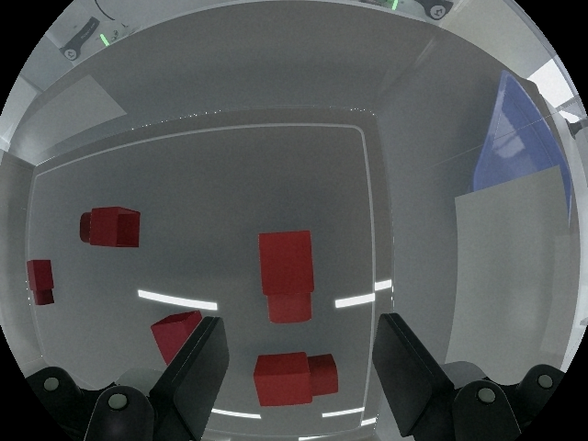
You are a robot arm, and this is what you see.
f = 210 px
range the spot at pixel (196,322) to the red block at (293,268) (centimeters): 8.7
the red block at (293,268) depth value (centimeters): 12.5
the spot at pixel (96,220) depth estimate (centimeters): 12.4
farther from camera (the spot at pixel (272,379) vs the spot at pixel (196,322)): spot at pixel (196,322)
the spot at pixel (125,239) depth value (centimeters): 15.3
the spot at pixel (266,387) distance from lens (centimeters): 11.5
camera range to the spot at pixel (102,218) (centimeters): 12.5
